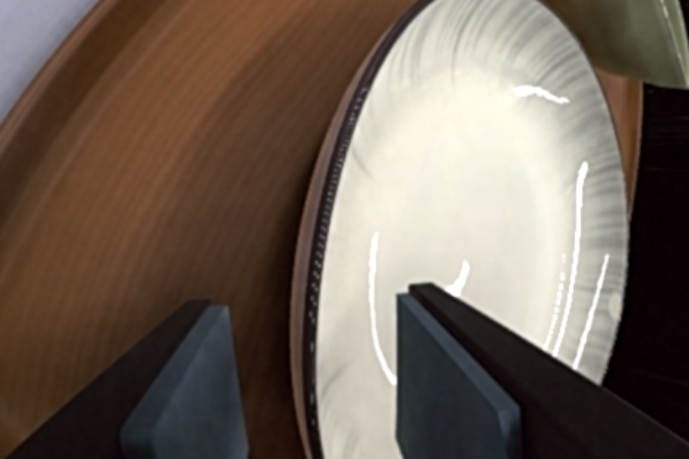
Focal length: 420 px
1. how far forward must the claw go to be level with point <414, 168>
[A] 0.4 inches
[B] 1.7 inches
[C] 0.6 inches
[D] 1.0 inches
B
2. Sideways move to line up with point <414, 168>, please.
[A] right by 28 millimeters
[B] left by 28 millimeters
A
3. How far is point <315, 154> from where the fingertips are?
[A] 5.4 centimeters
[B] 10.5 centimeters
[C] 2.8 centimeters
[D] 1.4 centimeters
A
